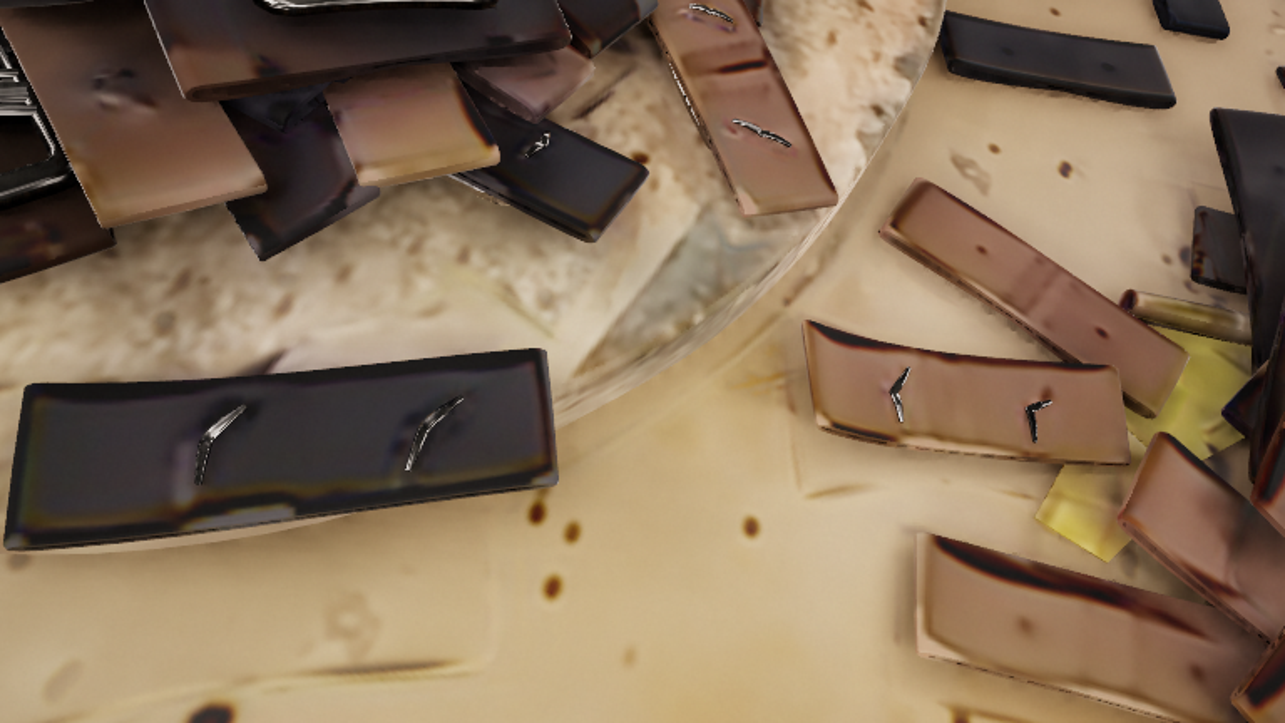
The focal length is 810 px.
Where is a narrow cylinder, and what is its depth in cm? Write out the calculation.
Position in the image: (1237, 323)
Opposite edges: (1118, 300), (1251, 330)
Span in the image = √((1251 − 1118)² + (330 − 300)²) = 136 px
Actual span ≈ 2.8 cm
Depth = focal length × actual span ÷ span in the image = 810 × 2.8 ÷ 136 = 16.7 cm
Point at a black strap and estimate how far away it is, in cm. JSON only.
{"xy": [974, 59], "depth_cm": 19.9}
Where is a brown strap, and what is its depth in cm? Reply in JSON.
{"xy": [748, 94], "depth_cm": 15.4}
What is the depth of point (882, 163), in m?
0.183
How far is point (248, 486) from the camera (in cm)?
10.4
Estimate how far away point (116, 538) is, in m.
0.097
